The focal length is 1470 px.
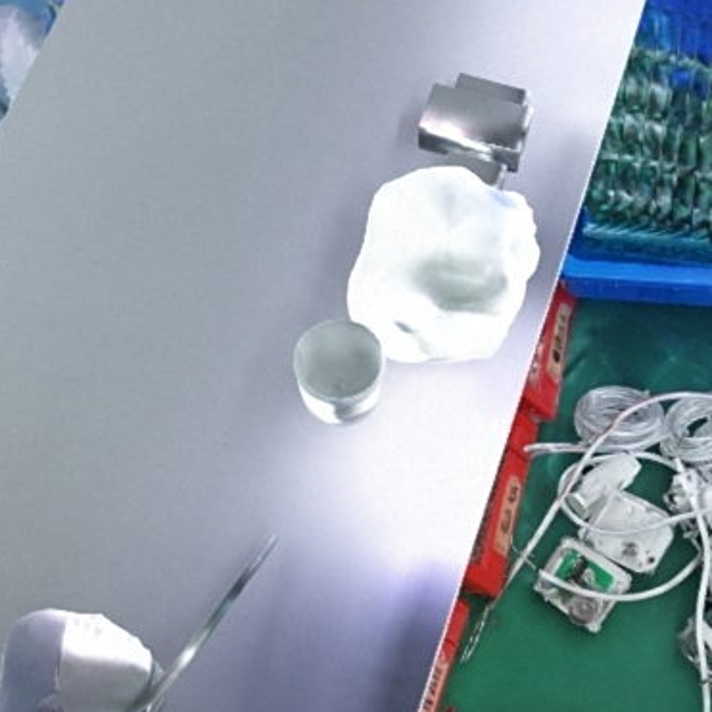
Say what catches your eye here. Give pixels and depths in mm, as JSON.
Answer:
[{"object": "grey rounded shell", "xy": [35, 693], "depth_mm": 659}]

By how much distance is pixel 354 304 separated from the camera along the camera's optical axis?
79.9cm

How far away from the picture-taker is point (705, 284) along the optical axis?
47.12 inches

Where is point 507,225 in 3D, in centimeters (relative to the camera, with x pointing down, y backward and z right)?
(-7.0, -78.9, 8.1)

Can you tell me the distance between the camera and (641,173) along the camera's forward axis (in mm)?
1257

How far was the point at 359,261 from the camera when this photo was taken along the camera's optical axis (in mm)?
803

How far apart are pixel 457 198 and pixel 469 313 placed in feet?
0.21

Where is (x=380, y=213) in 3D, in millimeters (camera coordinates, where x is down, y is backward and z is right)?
(-77, -796, 14)

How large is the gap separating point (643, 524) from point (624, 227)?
0.25m

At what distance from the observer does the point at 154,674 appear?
2.291 feet

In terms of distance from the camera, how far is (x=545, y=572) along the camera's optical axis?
120.7 cm

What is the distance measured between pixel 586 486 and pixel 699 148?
1.033 feet

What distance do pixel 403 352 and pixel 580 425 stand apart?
1.672ft

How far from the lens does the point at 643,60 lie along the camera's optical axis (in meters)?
1.30

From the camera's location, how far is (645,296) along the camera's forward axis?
49.71 inches
